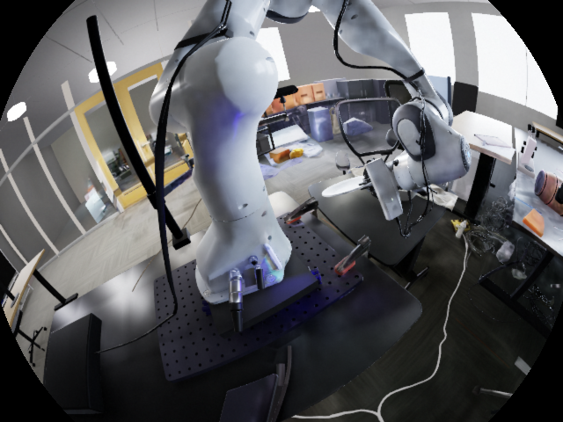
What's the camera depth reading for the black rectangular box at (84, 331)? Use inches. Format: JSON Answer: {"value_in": 11.9}
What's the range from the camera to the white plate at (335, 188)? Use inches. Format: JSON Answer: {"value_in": 28.5}
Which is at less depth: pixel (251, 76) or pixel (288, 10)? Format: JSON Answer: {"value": "pixel (251, 76)"}
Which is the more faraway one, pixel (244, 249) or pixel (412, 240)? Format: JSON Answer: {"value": "pixel (412, 240)"}
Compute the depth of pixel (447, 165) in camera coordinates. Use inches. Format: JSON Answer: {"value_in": 10.8}
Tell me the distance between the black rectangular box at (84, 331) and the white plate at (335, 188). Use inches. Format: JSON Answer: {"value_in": 37.6}
